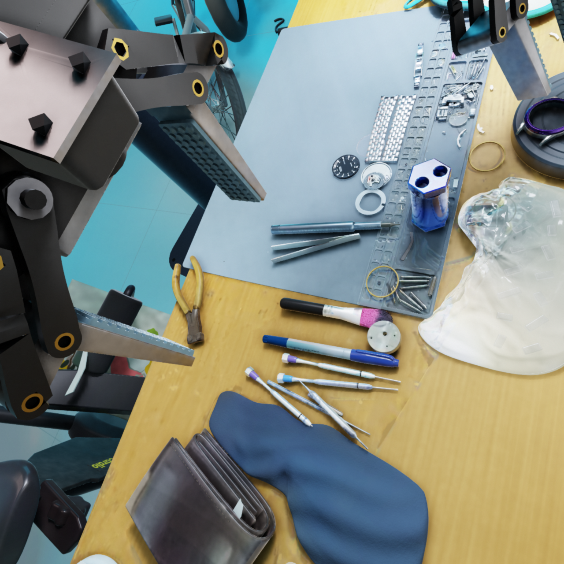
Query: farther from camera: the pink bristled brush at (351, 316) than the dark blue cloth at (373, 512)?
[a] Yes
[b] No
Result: a
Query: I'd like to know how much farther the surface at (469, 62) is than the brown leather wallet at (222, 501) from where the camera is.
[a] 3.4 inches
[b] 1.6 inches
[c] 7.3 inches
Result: a
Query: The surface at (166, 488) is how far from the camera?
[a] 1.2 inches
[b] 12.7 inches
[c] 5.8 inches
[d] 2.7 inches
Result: b
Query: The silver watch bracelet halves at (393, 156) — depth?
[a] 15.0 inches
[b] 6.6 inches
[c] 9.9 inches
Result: a
